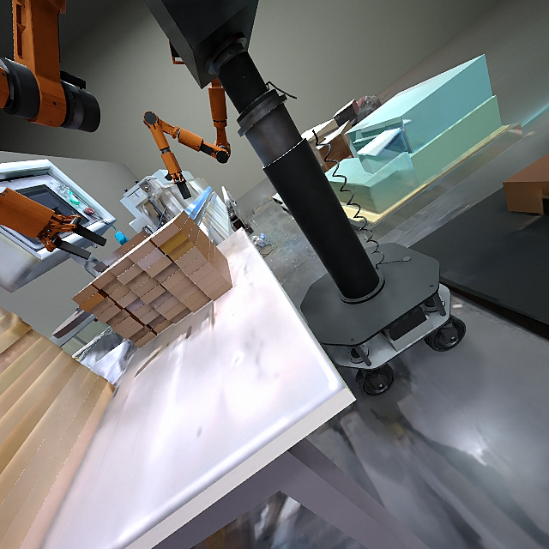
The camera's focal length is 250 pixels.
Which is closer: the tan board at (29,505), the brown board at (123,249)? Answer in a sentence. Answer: Of the tan board at (29,505) and the brown board at (123,249), nearest the camera position is the tan board.
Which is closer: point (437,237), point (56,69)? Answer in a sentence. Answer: Of point (437,237) and point (56,69), nearest the camera position is point (56,69).
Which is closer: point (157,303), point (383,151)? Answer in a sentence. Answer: Of point (157,303) and point (383,151), nearest the camera position is point (157,303).
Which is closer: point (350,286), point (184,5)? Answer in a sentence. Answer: Of point (350,286) and point (184,5), nearest the camera position is point (184,5).
